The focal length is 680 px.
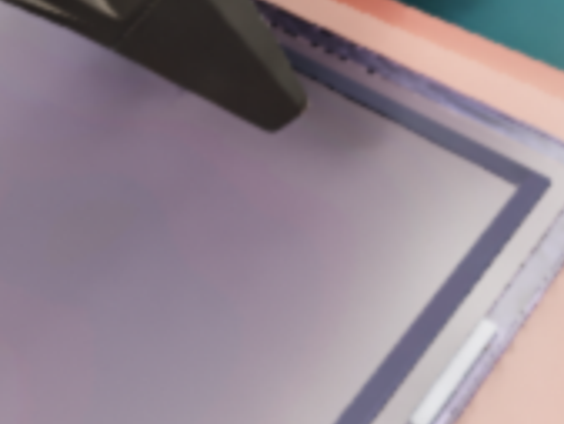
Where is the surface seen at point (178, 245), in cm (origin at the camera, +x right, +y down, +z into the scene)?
(-2.3, 0.7, 15.0)

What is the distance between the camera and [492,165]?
14.9 centimetres

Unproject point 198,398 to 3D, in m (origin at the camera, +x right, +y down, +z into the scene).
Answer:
(-0.016, 0.035, 0.131)

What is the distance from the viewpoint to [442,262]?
139 mm

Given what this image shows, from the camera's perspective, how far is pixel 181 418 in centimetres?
12.9

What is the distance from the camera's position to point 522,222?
0.463 ft

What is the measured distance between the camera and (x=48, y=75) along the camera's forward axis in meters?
0.187

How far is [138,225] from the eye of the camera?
0.507ft

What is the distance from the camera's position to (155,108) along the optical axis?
17.4 centimetres

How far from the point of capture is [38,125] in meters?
0.177

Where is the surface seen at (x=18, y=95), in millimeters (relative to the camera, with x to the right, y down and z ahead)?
(-72, -32, 184)

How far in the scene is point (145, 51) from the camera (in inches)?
5.07
